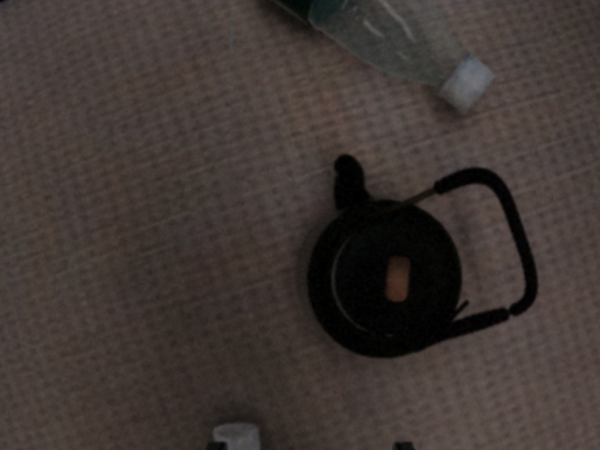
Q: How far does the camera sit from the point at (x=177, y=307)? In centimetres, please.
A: The distance between the lens and the point at (x=177, y=307) is 31.5 cm.
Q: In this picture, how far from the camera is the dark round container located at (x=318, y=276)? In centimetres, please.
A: From the viewpoint of this photo, the dark round container located at (x=318, y=276) is 26.0 cm away.
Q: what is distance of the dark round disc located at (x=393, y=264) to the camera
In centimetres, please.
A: In camera coordinates, the dark round disc located at (x=393, y=264) has a depth of 24.3 cm.
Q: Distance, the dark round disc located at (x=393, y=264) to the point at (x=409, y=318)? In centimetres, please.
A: The actual distance between the dark round disc located at (x=393, y=264) and the point at (x=409, y=318) is close to 3.2 cm.
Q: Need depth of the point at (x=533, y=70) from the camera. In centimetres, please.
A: In this image, the depth of the point at (x=533, y=70) is roughly 32.2 cm.
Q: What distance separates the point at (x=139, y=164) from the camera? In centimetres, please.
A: The distance between the lens and the point at (x=139, y=164) is 32.1 cm.
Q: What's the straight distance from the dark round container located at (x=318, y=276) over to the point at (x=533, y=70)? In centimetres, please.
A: The Euclidean distance from the dark round container located at (x=318, y=276) to the point at (x=533, y=70) measures 21.8 cm.
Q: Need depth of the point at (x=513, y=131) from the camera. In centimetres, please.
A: The point at (x=513, y=131) lies at roughly 31.9 cm from the camera.
